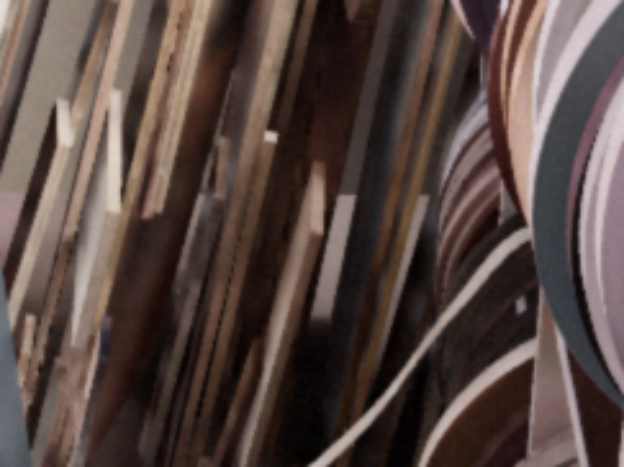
Operator: Tell me whether the dark brown roll at (x=509, y=381) is closer to the camera than the brown board offcut at (x=222, y=155). (yes/no)
Robot: Yes.
Operator: Quick one: pixel (x=548, y=327) or pixel (x=281, y=124), which is farther out from the camera?
Robot: pixel (x=281, y=124)
Operator: What distance is pixel (x=191, y=121) from the camera at in meters? Round it. Number only.
Robot: 2.3
Operator: Camera distance of pixel (x=543, y=393) in meters? Round it. Number only.
Robot: 1.1
Operator: I want the depth gap: how far behind pixel (x=145, y=178) is pixel (x=260, y=265) in meters? Round it. Number only.
Robot: 0.5
Operator: Work out how far pixel (x=181, y=178) is from the camera's viewpoint. Give it in meters. Round it. Number only.
Robot: 2.4
Operator: Please give distance of the dark brown roll at (x=509, y=381) from the brown board offcut at (x=222, y=155). Give it in meters. Round it. Number only.
Robot: 1.1
Operator: Estimate, in the real 3D scene, the distance from pixel (x=548, y=327) to pixel (x=181, y=178). Give it in meters. Round it. Number only.
Robot: 1.4
